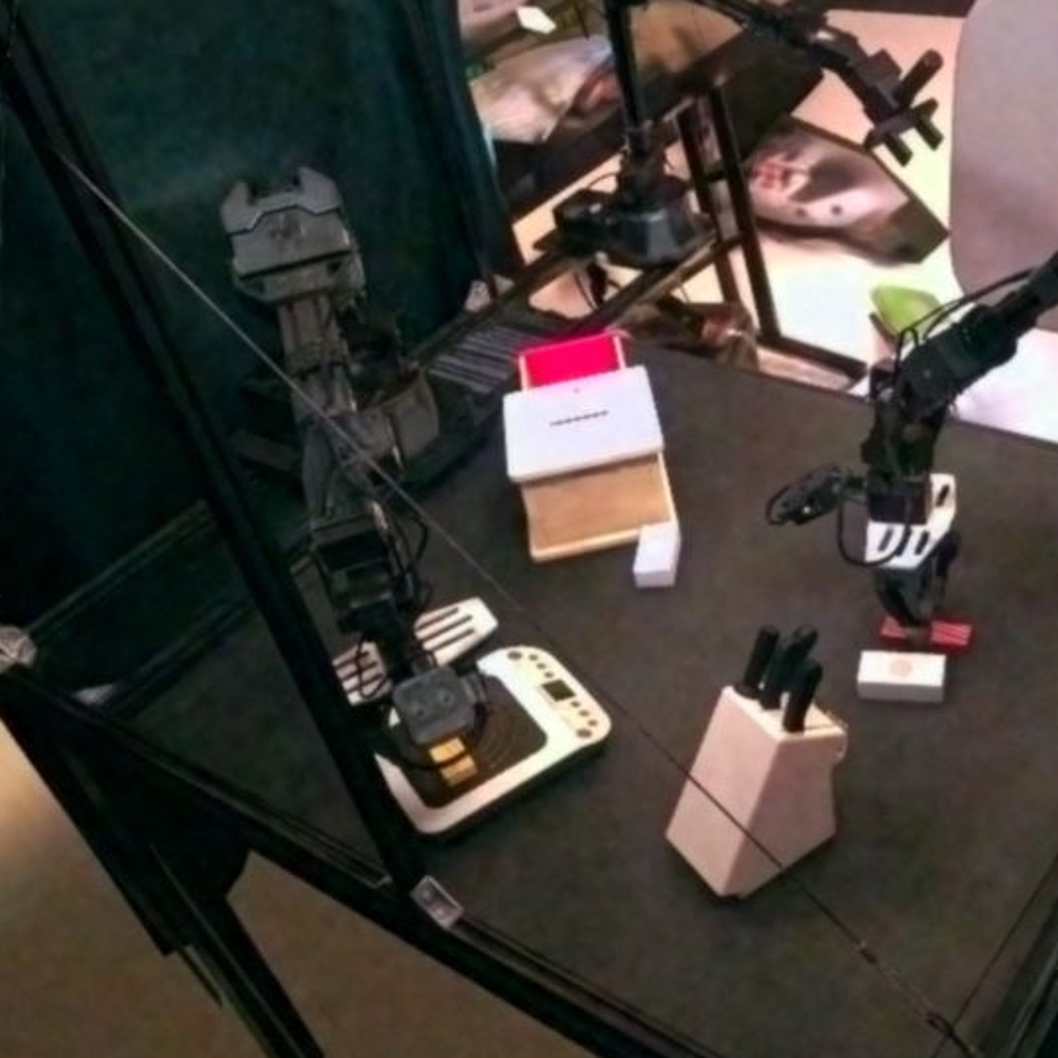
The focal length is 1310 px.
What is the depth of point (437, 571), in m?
1.328
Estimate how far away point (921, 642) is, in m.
1.121
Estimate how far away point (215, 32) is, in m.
1.359
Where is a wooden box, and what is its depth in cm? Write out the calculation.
Pixel: (608, 474)
Edges: (507, 462), (660, 429)
Size in pixels = sqrt((660 - 507)^2 + (462 - 429)^2) = 157 px
Real size: about 15.1 cm
Depth = focal length * real size / size in pixels = 1310 * 15.1 / 157 = 126.0 cm
